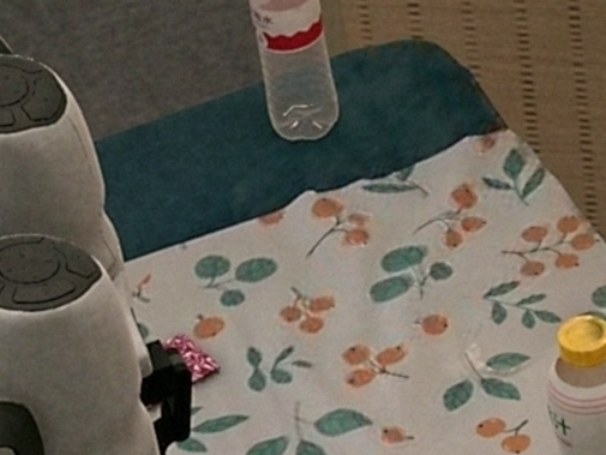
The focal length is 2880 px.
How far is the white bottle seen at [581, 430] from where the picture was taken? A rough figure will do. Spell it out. two hundred four centimetres
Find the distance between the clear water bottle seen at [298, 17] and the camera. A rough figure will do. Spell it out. two hundred fifty centimetres
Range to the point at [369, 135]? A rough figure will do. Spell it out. two hundred fifty-eight centimetres
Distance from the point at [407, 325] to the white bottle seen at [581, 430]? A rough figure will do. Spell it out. thirty-six centimetres
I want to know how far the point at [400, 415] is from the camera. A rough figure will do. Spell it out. two hundred twenty-nine centimetres
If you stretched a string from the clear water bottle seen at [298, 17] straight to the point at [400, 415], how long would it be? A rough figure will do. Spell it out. forty centimetres
